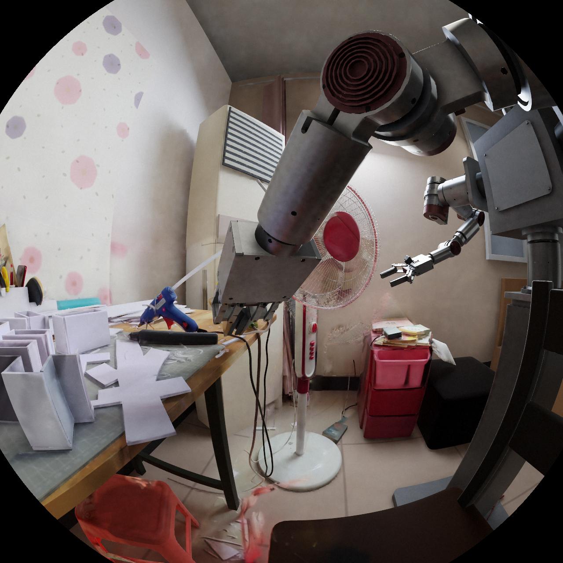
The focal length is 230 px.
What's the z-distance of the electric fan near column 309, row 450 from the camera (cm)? 82.5 centimeters.
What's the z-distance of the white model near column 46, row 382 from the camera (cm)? 7.5 centimeters.
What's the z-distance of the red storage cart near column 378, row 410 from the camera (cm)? 89.9 centimeters.
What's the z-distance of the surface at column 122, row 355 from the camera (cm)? 25.4 centimeters.
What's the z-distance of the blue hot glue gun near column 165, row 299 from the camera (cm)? 39.4 centimeters.
